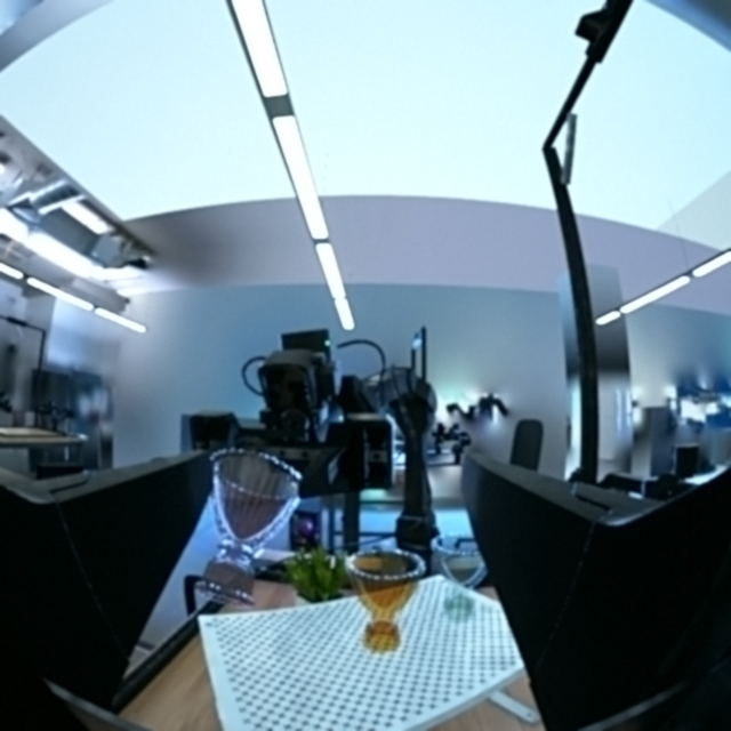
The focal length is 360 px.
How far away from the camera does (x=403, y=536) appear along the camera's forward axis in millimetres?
650

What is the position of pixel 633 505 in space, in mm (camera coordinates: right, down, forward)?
(39, 20, 40)

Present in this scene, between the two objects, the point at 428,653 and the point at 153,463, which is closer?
the point at 153,463

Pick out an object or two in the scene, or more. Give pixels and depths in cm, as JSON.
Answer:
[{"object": "amber glass container", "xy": [380, 570], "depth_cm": 31.1}, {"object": "translucent glass container", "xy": [256, 511], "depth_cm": 20.2}, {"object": "white perforated metal shelf", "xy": [215, 624], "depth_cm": 28.3}, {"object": "green potted plant", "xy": [326, 584], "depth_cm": 46.8}]

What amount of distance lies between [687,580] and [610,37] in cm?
88.0

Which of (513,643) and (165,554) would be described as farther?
(513,643)

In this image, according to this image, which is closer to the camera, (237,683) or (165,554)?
(165,554)

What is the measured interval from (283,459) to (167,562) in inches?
9.94

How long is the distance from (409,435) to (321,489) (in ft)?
1.463

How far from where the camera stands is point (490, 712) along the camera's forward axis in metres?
0.268

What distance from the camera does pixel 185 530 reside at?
0.071 m

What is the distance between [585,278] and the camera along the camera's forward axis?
70.7 centimetres

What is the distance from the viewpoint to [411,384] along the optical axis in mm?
607

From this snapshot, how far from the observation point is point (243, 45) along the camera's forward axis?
0.836 m

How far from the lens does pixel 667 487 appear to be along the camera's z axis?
0.534 meters

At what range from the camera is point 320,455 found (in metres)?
0.257

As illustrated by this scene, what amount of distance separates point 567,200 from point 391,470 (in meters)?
0.823

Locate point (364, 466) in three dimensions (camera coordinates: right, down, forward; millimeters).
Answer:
(0, 80, 279)
